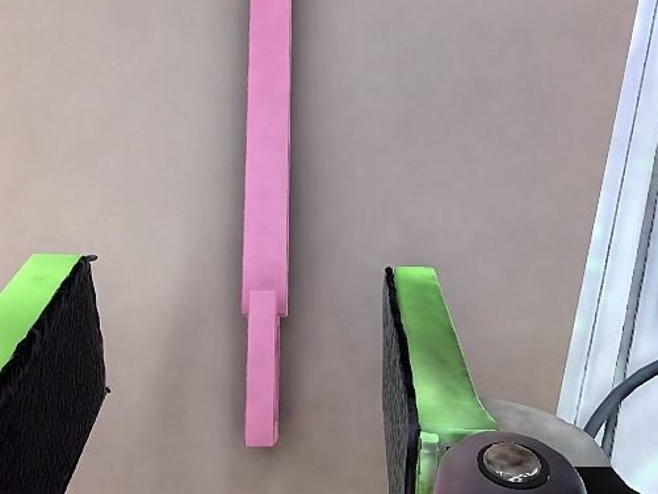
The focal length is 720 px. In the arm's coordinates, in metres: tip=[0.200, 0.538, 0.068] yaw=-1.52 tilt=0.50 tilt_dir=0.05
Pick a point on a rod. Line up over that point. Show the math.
Rod: pixel (262, 61)
Where the gripper would land: (264, 349)
Offset right in the picture ≈ -0.003 m
Offset up in the picture ≈ 0.068 m
Picture right, in the arm's axes = (cos(yaw), sin(yaw)) = (cos(-1.52), sin(-1.52)) = (0.051, -0.999)
Picture up, in the arm's axes = (-sin(yaw), cos(yaw)) = (0.999, 0.051)
Move = offset right * picture right + offset up * picture up = -0.003 * (0.051, -0.999) + 0.068 * (0.999, 0.051) = (0.068, 0.006) m
New position = tip + move = (0.200, 0.538) + (0.068, 0.006) = (0.268, 0.544) m
Length of the move = sqrt(0.068^2 + 0.006^2) = 0.068 m
Lined up already (within 0.02 m)? 0.068 >= 0.02, so no
